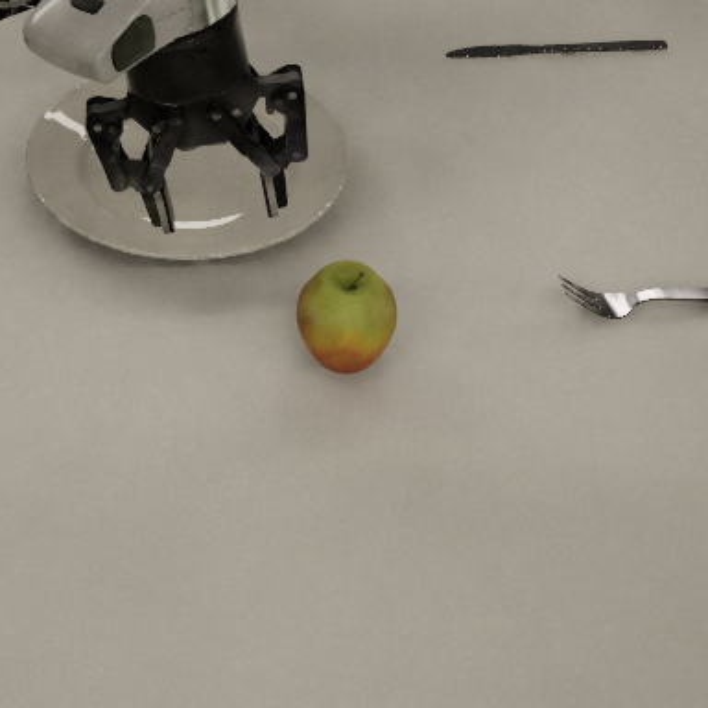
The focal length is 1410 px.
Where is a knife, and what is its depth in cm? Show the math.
Position in the image: (485, 50)
Edges: (448, 53), (667, 43)
Size in pixels = √((667 - 448)² + (53 - 43)²) = 219 px
Physical size ≈ 20.2 cm
Distance from the camera = focal length · physical size / size in pixels = 1410 · 20.2 / 219 = 130.1 cm
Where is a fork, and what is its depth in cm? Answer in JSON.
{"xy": [613, 306], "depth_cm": 103.2}
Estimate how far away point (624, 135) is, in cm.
118.7
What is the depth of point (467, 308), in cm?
103.1
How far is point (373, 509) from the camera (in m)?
0.90
